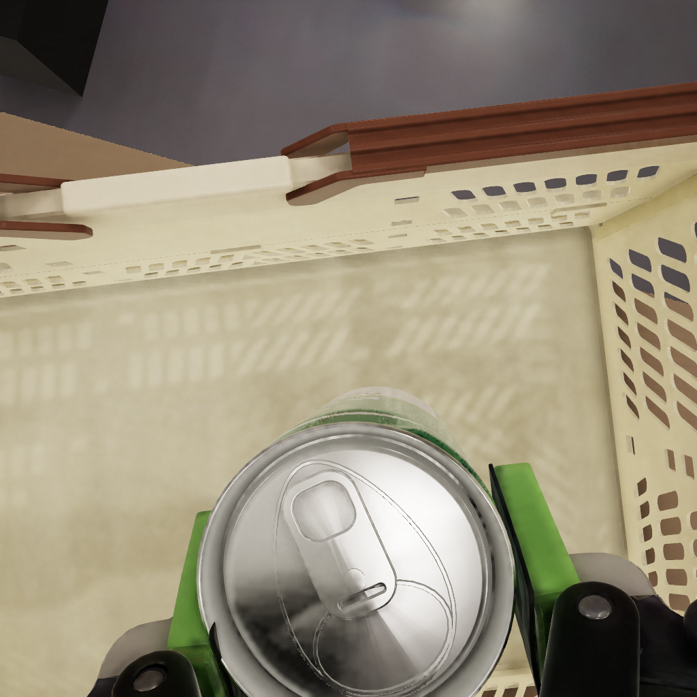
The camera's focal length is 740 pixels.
The depth of the green drink can near (330, 556) is 12.2 cm.
The real-world distance between the green drink can near (330, 556) and the surface at (611, 88) is approximately 135.3 cm.
The distance from the camera to the surface at (564, 672) comes out to 10.0 cm.
The surface at (371, 650) is at a depth of 12.2 cm.
Seen from the camera, the surface at (166, 604) lies at a depth of 41.4 cm.
The estimated depth of the surface at (26, 259) from the camera is 29.1 cm.
The z-distance from the camera to the surface at (611, 88) is 129.5 cm.
The camera is separated from the surface at (355, 86) by 130.9 cm.
